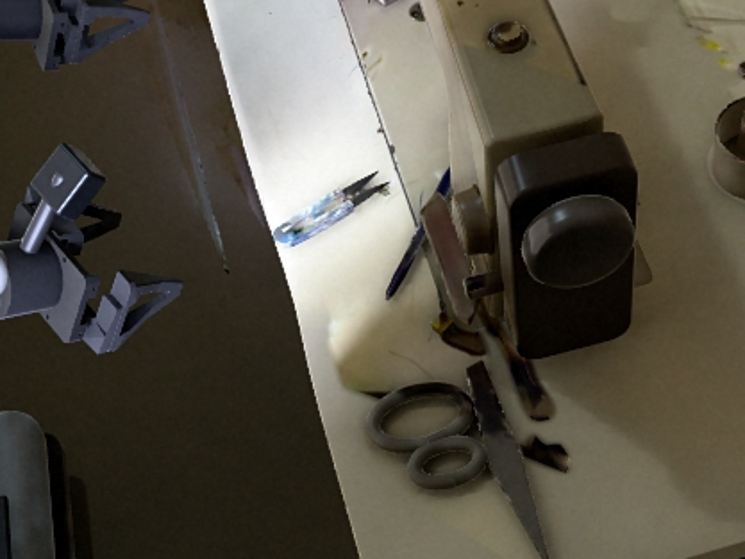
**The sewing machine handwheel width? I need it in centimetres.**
7.9 centimeters

